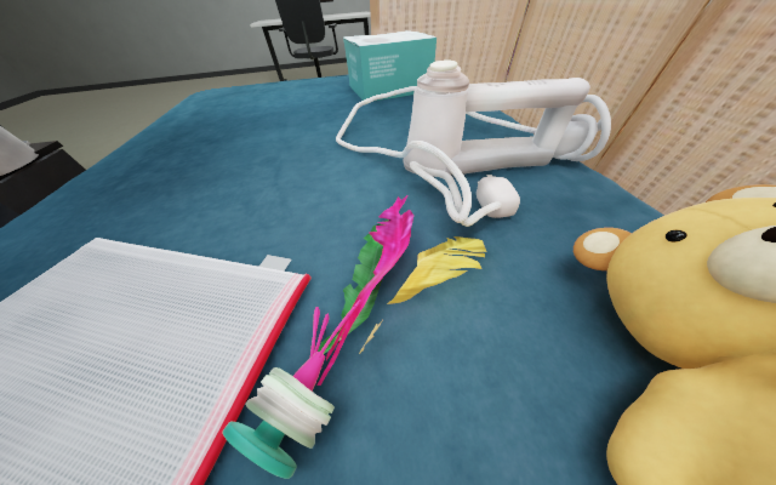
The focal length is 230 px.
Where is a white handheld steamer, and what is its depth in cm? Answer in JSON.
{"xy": [434, 123], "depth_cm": 24.4}
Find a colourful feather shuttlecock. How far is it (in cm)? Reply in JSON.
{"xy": [273, 401], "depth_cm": 10.2}
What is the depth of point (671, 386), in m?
0.10
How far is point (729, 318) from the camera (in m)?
0.09
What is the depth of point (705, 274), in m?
0.10
